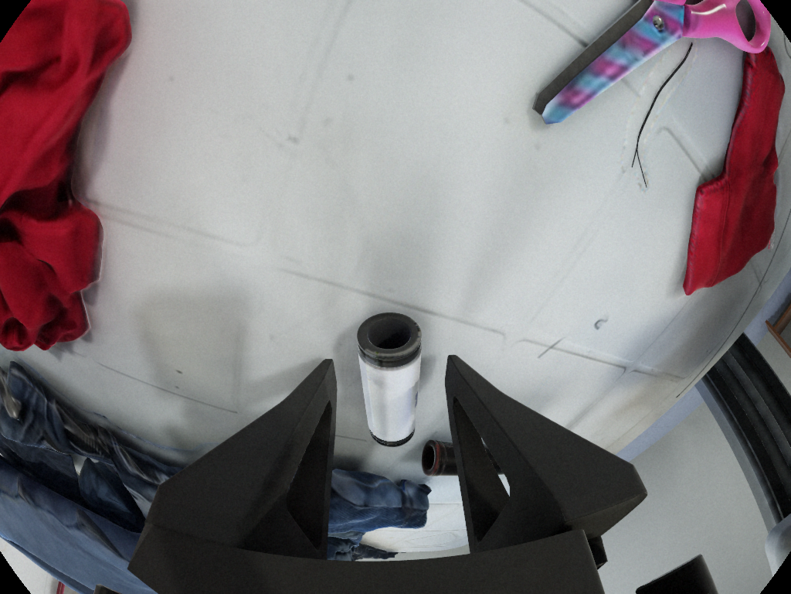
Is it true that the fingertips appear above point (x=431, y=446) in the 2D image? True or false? True.
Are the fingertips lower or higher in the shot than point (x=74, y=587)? Higher.
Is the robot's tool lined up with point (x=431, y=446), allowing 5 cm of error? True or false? False.
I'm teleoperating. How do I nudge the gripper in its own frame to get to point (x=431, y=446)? 2.1 cm right / 6.9 cm down / 1.2 cm forward.
